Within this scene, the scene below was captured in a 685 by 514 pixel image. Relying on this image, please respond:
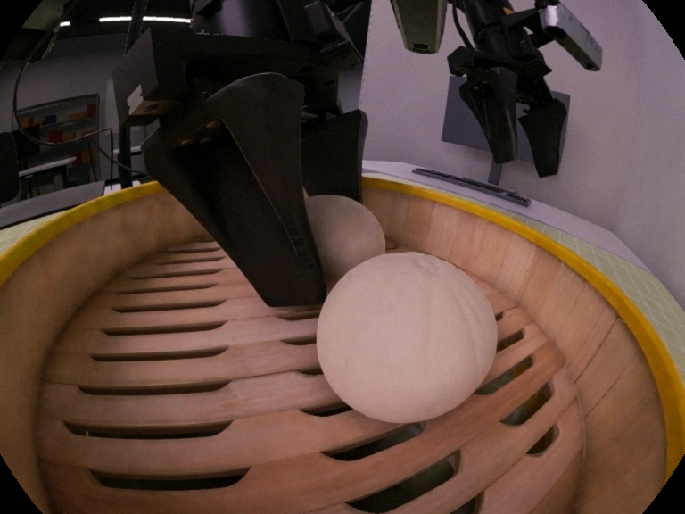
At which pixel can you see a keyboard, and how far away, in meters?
[471, 186], 0.794 meters

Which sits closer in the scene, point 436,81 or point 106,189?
point 106,189

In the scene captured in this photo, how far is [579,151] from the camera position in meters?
0.779

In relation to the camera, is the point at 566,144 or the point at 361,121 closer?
the point at 361,121

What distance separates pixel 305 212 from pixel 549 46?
1446 mm

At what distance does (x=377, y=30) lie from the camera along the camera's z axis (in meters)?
1.259

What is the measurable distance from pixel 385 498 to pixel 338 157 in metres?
0.154

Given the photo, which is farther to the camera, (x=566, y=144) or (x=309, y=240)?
(x=566, y=144)

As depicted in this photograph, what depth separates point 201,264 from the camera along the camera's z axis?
0.126 m

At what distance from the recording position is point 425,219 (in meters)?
0.170

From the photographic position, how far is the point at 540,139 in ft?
0.635

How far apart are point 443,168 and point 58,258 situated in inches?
56.45

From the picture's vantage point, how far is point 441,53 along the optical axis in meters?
1.072

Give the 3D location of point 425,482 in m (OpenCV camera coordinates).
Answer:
(0.027, 0.074, 0.065)

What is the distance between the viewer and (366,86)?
1.446 m

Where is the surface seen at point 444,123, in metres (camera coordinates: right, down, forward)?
(0.457, -0.596, 1.059)

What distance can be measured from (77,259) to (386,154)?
1.577 meters

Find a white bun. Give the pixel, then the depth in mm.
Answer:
(418, 306), 54 mm

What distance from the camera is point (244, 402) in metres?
0.062
